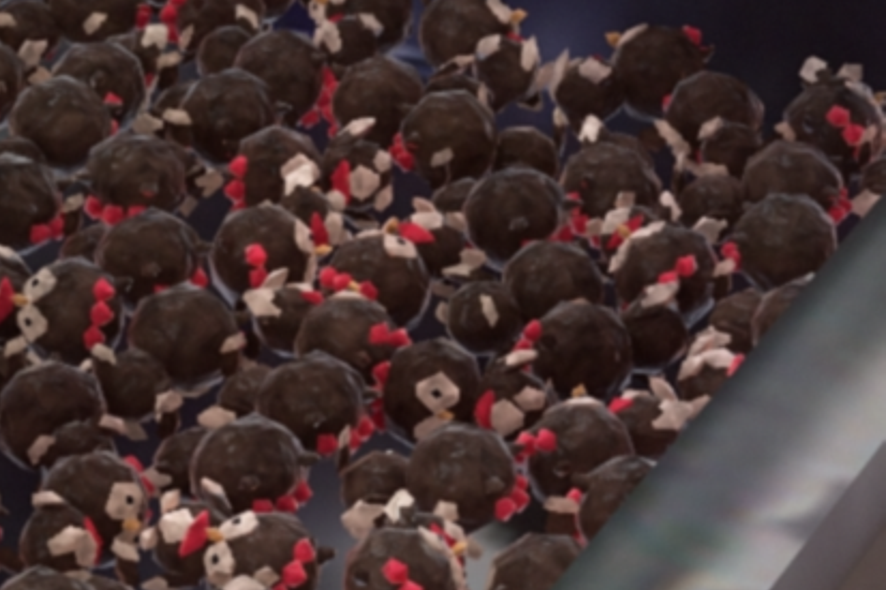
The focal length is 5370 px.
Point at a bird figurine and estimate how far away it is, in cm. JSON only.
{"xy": [425, 546], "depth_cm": 101.1}
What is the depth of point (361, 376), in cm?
107.1
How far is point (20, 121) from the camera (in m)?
1.18
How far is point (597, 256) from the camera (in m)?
1.17
